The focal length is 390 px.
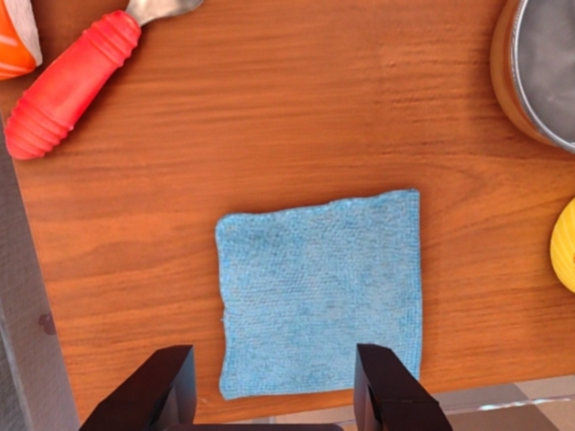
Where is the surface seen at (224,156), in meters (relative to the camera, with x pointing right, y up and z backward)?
(-0.030, 0.028, -0.189)

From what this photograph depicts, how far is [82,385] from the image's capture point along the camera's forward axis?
0.211 meters

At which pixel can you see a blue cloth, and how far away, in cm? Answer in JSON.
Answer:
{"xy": [299, 292], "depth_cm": 19.5}

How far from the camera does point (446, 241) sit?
0.658 ft

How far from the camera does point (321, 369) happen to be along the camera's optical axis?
0.204 metres

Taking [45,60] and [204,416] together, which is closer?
[45,60]

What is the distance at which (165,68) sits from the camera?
0.592 ft

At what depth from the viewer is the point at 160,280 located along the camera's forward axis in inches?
7.89

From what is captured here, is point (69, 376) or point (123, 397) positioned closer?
point (123, 397)

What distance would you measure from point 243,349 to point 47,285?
0.104 meters

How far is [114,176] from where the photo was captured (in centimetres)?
18.9

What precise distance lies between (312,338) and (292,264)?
4.2cm

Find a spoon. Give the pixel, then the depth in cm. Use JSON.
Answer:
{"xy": [62, 109], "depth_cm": 16.8}

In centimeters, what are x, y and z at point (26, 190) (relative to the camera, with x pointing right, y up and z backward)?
(-12.5, 1.2, -19.0)

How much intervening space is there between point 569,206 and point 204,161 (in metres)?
0.184

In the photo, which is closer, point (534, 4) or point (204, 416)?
point (534, 4)

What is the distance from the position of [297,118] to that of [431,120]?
0.214 feet

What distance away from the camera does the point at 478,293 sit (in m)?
0.207

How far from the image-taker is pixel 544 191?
0.646 feet
